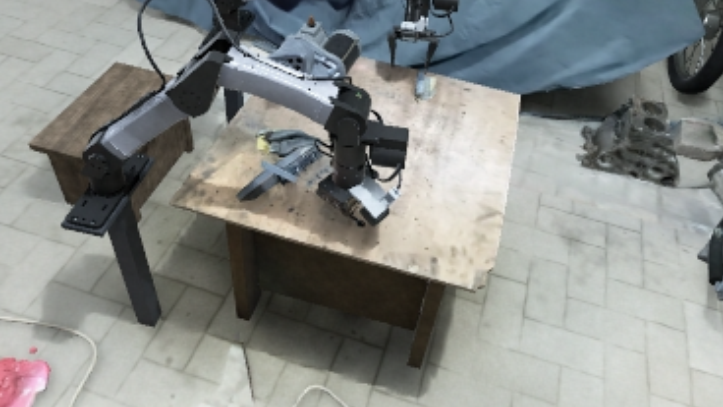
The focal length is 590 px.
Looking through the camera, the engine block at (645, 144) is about 1.9 meters away.
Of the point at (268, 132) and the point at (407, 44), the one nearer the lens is the point at (268, 132).
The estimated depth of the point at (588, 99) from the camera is 2.3 meters.
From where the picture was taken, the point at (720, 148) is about 2.1 meters away.
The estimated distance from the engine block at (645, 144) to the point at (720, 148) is 0.4 meters.
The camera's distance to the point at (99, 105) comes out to 1.7 meters.
